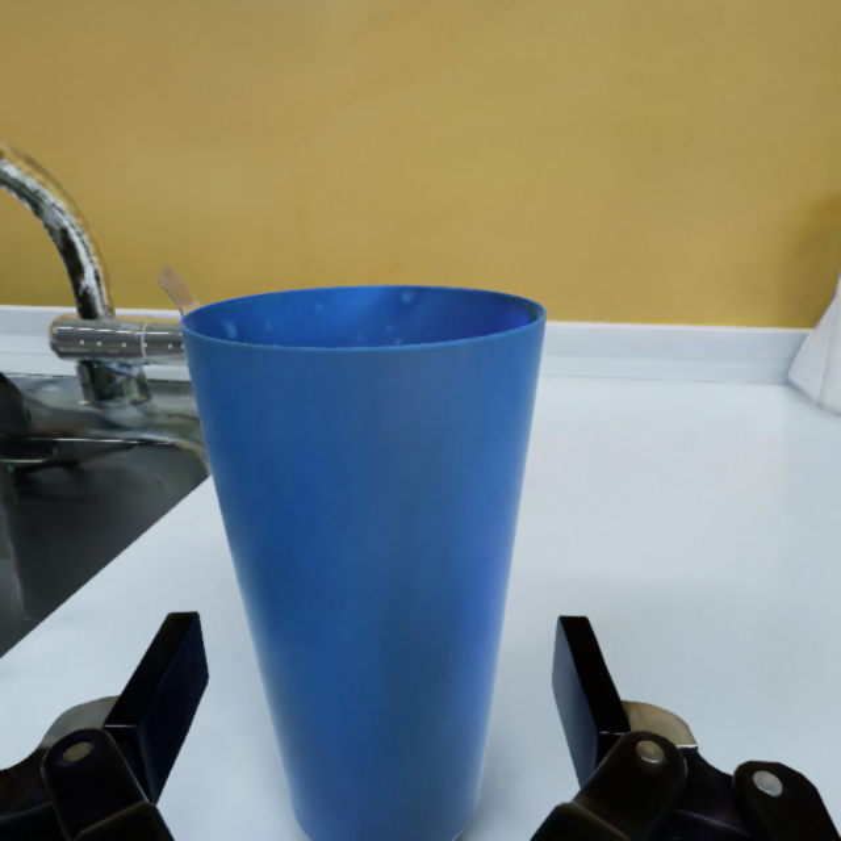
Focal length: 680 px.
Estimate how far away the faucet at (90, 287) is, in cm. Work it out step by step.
Physical size ≈ 23.2 cm
Edge pixels: (17, 147), (150, 400)
Apparent size = √((150 - 17)² + (400 - 147)²) = 286 px
Distance from the camera = focal length × physical size / apparent size = 680 × 23.2 / 286 = 55.2 cm
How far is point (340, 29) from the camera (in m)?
0.623
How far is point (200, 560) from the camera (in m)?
0.340
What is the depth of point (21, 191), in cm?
52.6
